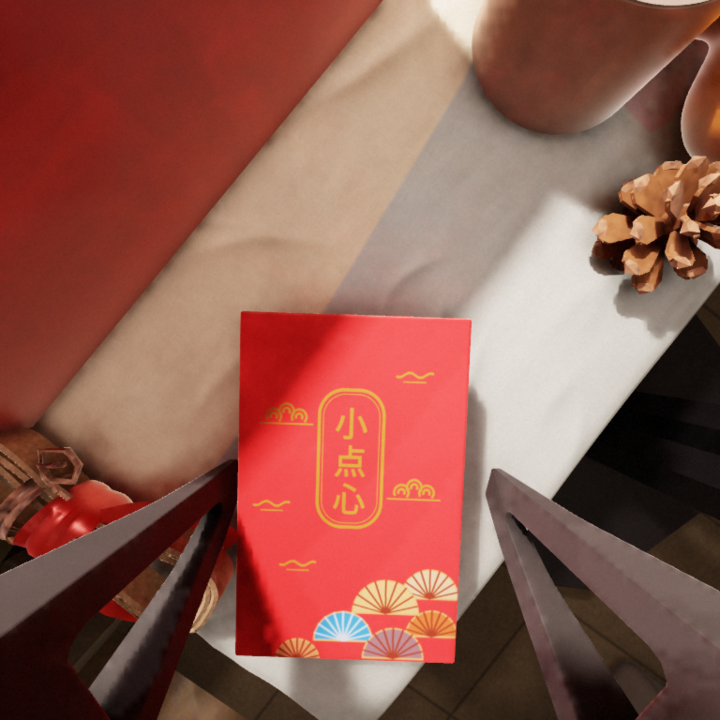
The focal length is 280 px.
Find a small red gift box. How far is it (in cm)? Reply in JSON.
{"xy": [367, 493], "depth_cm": 9.5}
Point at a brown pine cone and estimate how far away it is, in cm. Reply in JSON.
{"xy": [646, 229], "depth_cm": 10.9}
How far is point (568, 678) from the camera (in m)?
0.07
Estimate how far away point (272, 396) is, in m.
0.09
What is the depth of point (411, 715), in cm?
90.3
